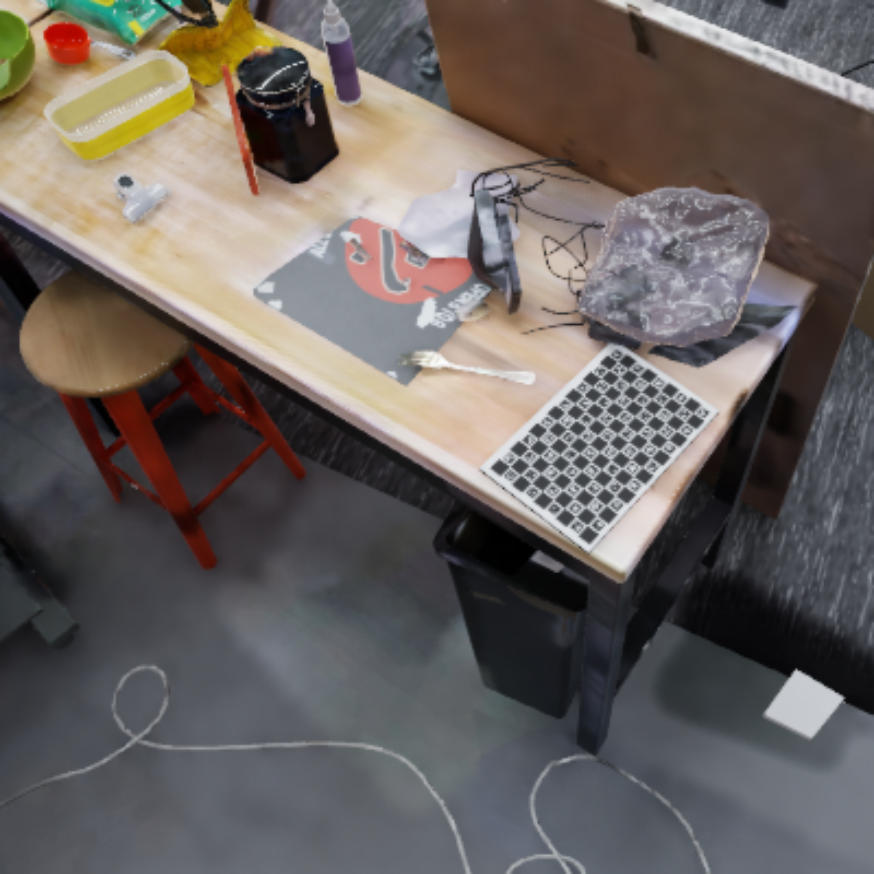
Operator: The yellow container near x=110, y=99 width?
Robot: 0.13 m
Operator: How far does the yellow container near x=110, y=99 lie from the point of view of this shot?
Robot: 1.69 m
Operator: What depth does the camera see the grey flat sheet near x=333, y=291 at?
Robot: 1.49 m
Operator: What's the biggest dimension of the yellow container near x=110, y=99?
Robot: 0.24 m
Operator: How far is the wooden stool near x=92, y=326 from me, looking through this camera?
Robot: 1.85 m
